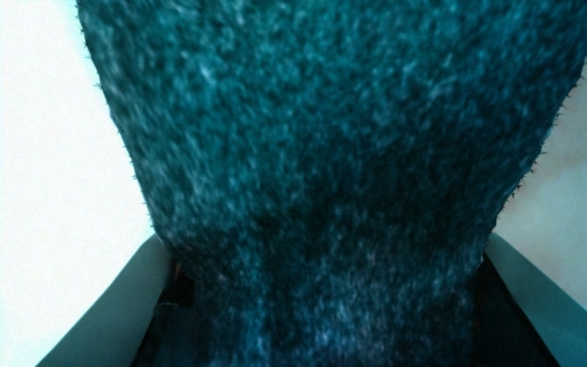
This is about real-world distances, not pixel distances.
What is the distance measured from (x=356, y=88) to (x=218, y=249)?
0.92 inches

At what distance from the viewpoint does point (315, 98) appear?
0.064 metres

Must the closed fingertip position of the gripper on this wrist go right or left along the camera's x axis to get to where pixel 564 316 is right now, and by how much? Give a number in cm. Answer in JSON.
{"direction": "right", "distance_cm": 2.1}

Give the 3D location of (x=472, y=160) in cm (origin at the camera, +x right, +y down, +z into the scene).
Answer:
(1.8, -0.2, 6.9)

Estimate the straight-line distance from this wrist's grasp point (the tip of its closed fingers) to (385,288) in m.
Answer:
0.014

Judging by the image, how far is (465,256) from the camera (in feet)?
0.247

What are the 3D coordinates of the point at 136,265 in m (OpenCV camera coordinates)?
(-0.017, 0.009, 0.074)

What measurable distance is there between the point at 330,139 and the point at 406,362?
29 millimetres

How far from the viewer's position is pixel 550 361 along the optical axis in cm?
5.5

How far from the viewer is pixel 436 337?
78 mm

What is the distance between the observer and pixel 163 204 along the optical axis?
7.2cm

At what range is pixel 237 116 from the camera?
6.7 cm

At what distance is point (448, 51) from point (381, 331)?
0.033m

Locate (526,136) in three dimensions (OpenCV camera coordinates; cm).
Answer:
(2.4, -0.5, 6.8)

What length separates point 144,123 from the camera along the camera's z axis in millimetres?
69

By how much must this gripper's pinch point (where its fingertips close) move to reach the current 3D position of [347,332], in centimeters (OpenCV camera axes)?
(0.1, 0.6, -1.2)

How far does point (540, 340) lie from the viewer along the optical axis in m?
0.058

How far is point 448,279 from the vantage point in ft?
0.248
